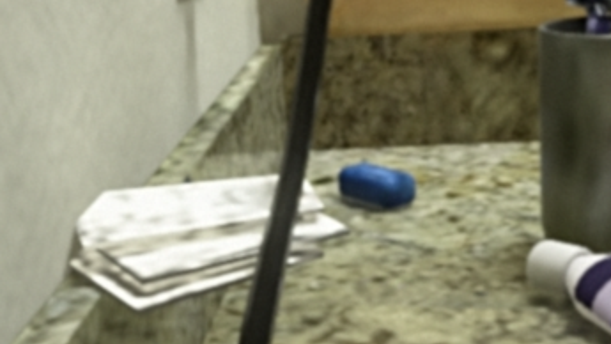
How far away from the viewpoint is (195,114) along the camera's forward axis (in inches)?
23.00

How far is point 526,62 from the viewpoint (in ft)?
2.621

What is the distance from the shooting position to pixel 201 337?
496 mm

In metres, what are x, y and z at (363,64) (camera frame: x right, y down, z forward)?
(0.041, -0.074, 0.809)

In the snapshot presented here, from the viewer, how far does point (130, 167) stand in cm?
45.2

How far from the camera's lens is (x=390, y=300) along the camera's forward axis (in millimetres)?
538

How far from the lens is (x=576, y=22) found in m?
0.586

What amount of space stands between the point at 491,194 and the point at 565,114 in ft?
0.518

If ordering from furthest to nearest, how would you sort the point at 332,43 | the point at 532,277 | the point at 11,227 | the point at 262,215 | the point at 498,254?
the point at 332,43
the point at 498,254
the point at 532,277
the point at 262,215
the point at 11,227

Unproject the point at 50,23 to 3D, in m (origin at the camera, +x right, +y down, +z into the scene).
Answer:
(-0.079, -0.046, 0.361)

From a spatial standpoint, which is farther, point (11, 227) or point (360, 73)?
point (360, 73)

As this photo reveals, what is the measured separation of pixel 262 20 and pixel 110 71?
15.90 inches

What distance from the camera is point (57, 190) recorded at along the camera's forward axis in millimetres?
362

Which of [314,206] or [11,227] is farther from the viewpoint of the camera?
[314,206]

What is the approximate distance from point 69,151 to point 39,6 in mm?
50

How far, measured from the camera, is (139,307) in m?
0.330

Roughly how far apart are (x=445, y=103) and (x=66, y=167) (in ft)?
1.557
